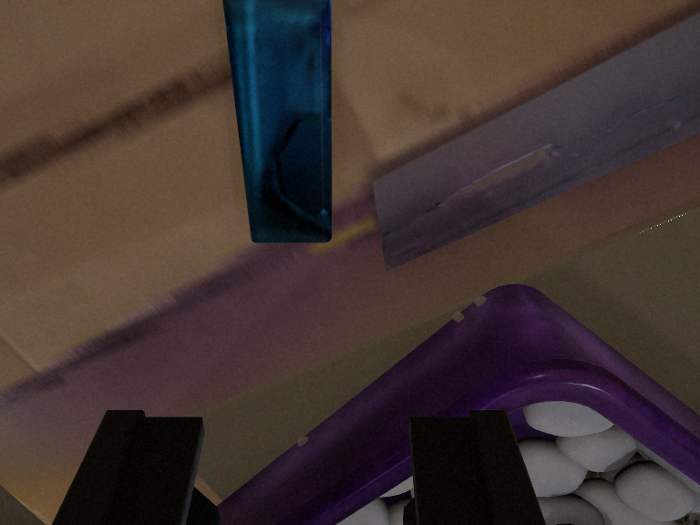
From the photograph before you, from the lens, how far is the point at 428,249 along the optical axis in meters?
0.203

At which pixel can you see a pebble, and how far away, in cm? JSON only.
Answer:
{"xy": [661, 491], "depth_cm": 23.3}

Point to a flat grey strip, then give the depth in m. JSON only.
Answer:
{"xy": [411, 213], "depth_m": 0.196}

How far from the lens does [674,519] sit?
0.242 meters

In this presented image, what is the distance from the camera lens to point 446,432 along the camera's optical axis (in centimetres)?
8.9

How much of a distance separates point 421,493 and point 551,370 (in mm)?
90

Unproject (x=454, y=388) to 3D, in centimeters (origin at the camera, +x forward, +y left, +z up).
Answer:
(19.4, -2.8, -3.4)

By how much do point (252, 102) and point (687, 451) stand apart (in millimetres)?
134

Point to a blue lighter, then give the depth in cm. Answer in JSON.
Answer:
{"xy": [298, 49], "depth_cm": 16.2}

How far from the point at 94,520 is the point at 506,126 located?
138 mm

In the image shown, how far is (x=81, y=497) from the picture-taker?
0.080 meters

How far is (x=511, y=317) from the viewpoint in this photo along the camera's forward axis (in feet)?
0.648

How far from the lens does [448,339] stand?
21.3cm

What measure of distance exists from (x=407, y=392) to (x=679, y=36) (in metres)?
0.117

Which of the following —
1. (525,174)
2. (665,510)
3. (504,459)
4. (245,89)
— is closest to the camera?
(504,459)

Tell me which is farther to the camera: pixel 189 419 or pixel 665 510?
pixel 665 510

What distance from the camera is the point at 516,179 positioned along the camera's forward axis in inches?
7.49

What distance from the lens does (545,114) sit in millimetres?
180

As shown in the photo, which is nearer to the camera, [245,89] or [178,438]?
[178,438]

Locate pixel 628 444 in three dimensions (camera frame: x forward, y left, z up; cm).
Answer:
(23.6, -9.1, -5.9)
